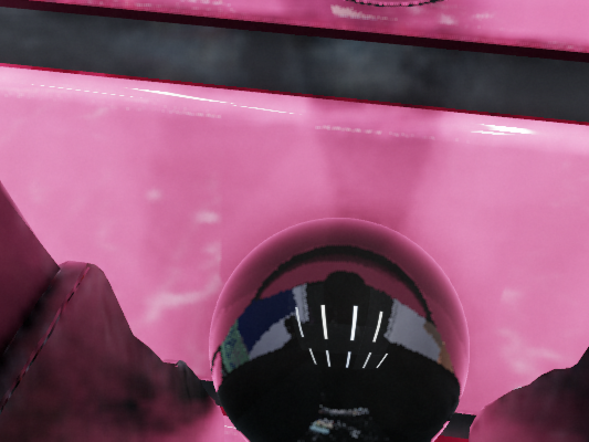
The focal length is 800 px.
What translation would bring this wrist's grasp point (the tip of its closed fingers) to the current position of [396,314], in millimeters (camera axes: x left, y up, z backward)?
(-4, 13, 21)

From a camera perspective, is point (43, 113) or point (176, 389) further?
point (43, 113)

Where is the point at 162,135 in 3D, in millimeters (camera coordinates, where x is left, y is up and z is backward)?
(16, 10, -95)

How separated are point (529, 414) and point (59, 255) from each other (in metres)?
0.065

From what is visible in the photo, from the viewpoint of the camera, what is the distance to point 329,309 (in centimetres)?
8.2

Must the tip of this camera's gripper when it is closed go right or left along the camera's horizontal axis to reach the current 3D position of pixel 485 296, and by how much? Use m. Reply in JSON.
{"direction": "right", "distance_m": 0.019}

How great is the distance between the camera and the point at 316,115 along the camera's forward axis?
91 millimetres

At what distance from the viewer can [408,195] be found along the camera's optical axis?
3.79 inches

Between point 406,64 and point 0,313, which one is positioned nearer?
point 0,313

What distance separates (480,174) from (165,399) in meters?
0.046

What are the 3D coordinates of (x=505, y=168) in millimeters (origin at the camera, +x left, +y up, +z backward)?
(-24, 6, -92)

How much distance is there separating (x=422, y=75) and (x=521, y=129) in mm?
13

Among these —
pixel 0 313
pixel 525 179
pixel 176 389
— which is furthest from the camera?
pixel 525 179

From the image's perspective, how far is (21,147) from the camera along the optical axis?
0.324 ft

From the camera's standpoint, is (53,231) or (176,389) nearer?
(176,389)

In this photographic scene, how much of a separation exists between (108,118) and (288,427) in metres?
0.041

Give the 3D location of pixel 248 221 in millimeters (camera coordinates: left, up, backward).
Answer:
(6, 0, -102)

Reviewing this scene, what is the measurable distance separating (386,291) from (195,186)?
1.15 inches

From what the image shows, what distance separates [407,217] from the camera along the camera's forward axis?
0.098m

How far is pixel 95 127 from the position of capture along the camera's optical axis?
0.096 metres

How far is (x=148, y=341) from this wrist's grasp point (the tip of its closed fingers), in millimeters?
32

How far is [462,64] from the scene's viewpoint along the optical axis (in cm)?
8.7

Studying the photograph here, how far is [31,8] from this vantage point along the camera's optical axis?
0.294ft

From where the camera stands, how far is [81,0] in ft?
0.284

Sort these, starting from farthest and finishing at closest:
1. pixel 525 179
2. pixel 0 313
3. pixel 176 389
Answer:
pixel 525 179 > pixel 176 389 > pixel 0 313
